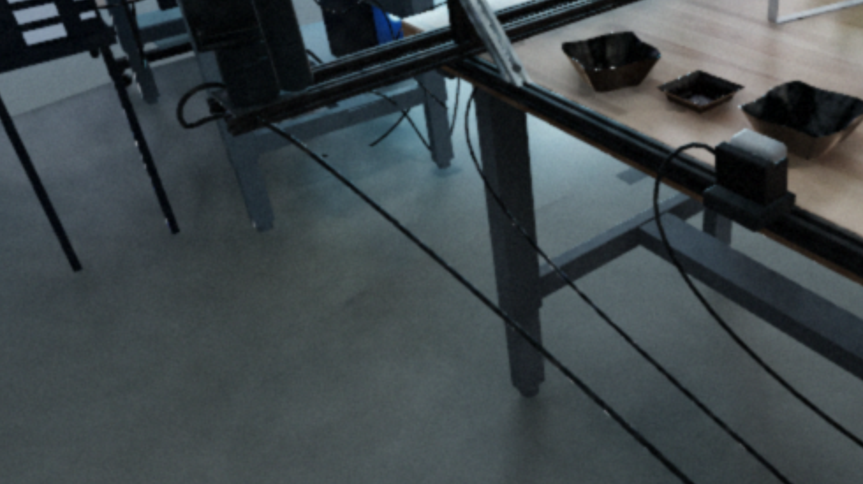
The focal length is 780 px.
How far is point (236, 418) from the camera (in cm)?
149.5
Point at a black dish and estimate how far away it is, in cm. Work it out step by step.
Location: (601, 57)
Endpoints: (576, 69), (659, 52)
Apparent size = √((659 − 576)² + (69 − 52)²) = 85 px
True size ≈ 8.9 cm
Distance = focal length × true size ÷ apparent size = 780 × 8.9 ÷ 85 = 81.7 cm
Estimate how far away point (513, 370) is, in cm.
146.1
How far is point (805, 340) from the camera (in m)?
1.244
